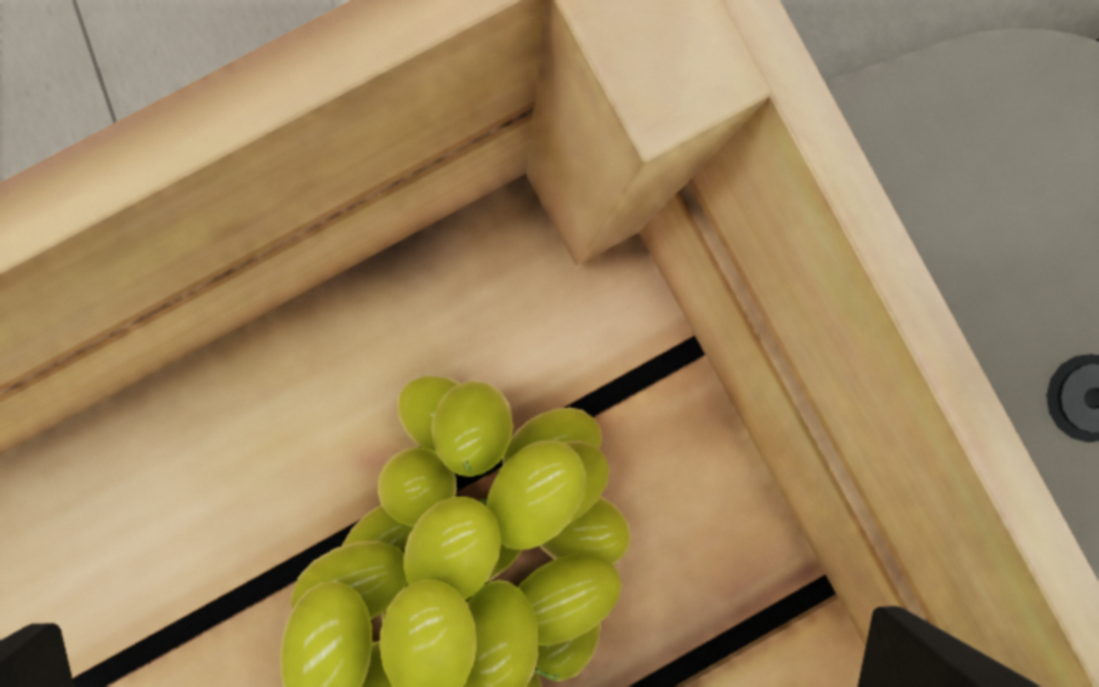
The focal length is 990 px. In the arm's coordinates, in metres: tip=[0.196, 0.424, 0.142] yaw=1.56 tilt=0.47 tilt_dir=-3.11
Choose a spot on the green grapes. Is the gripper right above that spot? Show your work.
Green grapes: pixel (430, 617)
Going straight down, the gripper lands at: (491, 527)
Offset right in the picture ≈ -0.012 m
Offset up in the picture ≈ -0.015 m
Picture right, in the arm's axes = (cos(yaw), sin(yaw)) = (cos(1.56), sin(1.56)) = (0.011, 1.000)
Picture up, in the arm's axes = (-sin(yaw), cos(yaw)) = (-1.000, 0.011)
Move = offset right × picture right + offset up × picture up = -0.012 × (0.011, 1.000) + (-0.015) × (-1.000, 0.011) = (0.015, -0.012) m
Target = tip + move = (0.196, 0.424) + (0.015, -0.012) = (0.211, 0.412) m
Length of the move = √(0.015² + (-0.012)²) = 0.019 m
Lined up (within 0.02 m)? 0.019 < 0.02, so yes
